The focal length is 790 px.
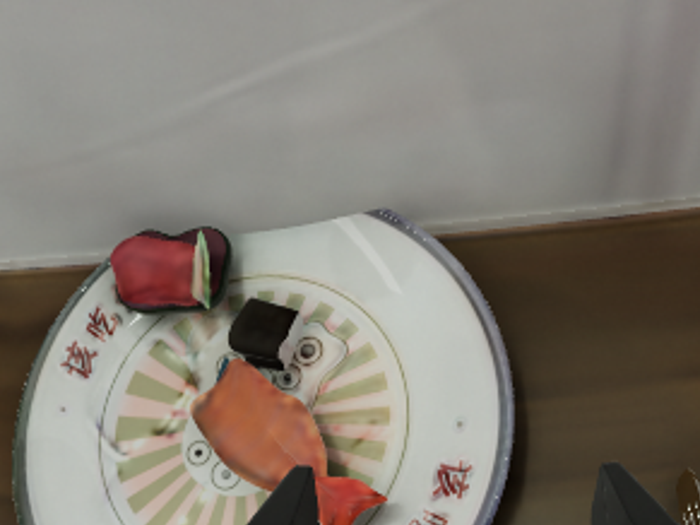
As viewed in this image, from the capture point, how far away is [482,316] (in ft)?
0.870

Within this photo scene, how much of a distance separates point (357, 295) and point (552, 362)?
77 millimetres

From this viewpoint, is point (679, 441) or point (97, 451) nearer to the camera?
point (679, 441)

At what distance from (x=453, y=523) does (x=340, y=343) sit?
0.082m

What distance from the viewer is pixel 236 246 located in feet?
1.041

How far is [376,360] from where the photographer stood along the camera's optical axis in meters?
0.282

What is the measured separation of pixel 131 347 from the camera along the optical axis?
31.0 cm

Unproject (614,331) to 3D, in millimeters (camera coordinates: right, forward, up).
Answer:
(96, 276, -26)

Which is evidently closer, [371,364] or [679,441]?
[679,441]

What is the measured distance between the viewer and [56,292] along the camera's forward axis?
35.1 centimetres

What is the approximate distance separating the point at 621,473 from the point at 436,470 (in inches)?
5.70

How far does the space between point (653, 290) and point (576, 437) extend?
0.212 feet

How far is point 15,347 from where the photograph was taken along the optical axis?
34.0 centimetres

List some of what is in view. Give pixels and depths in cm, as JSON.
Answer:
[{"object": "shrimp sushi", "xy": [258, 444], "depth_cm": 24.8}, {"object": "red tuna sushi", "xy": [147, 266], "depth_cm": 29.9}]

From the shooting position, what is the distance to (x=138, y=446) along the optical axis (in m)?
0.287

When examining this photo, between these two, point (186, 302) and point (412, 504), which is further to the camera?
point (186, 302)

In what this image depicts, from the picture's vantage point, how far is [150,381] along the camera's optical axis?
30.1cm

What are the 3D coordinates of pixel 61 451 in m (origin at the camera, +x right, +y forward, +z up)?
(-0.112, 0.288, -0.075)
